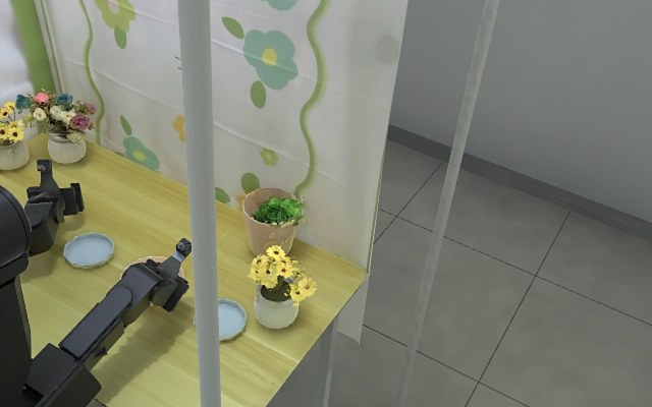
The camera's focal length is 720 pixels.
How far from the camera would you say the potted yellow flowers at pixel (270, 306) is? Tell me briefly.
That's 1.46 meters.
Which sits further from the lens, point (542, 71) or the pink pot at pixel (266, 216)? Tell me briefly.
It would be point (542, 71).
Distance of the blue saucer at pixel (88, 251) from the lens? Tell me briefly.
That's 1.63 meters.
